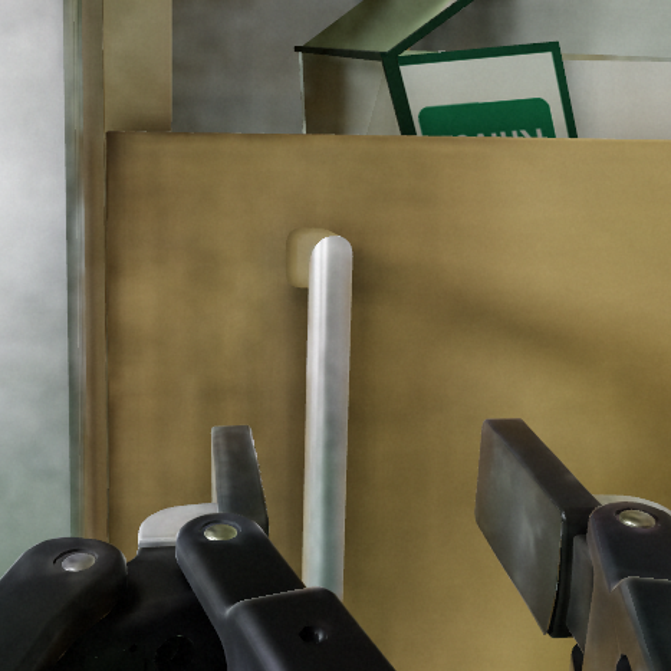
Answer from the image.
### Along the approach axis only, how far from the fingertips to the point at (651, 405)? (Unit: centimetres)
Along the tool axis, the point at (651, 405) sits beyond the tool tip by 6.3 cm.

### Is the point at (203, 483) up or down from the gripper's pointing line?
In the end effector's frame, pointing straight at the point at (203, 483) requires the gripper to move down.

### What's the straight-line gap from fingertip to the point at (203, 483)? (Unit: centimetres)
The point at (203, 483) is located 7.2 cm from the end effector's fingertips.

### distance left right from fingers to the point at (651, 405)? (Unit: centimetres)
For the fingers to line up with the point at (651, 405), the hand should shift 8.9 cm to the right.

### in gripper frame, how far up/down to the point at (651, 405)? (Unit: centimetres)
The up/down move of the end effector in its own frame that lines it up with the point at (651, 405) is 1.4 cm down.

